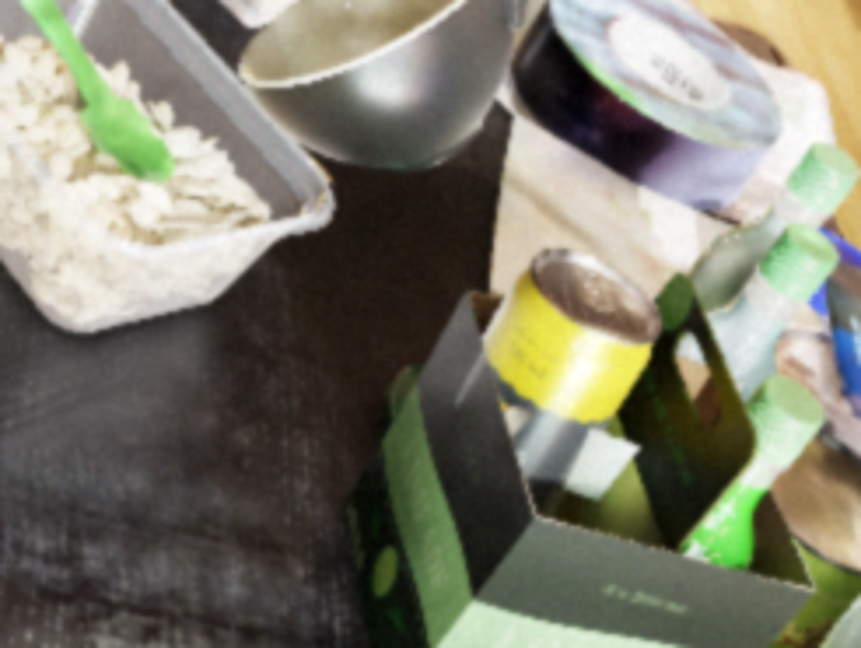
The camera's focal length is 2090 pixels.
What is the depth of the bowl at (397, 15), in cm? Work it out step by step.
Real size ~ 9.8 cm
Opposite edges: (277, 124), (503, 11)
Apparent size = sqrt((503 - 277)**2 + (124 - 11)**2) = 253 px
Distance = focal length * real size / apparent size = 2090 * 9.8 / 253 = 81.0 cm
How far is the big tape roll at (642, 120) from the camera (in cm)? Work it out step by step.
Real size ~ 15.1 cm
Opposite edges: (532, 21), (765, 160)
Apparent size = sqrt((765 - 532)**2 + (160 - 21)**2) = 271 px
Distance = focal length * real size / apparent size = 2090 * 15.1 / 271 = 116.5 cm
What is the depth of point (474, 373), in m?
0.772
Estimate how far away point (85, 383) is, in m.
0.825
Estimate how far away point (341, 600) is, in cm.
79.6
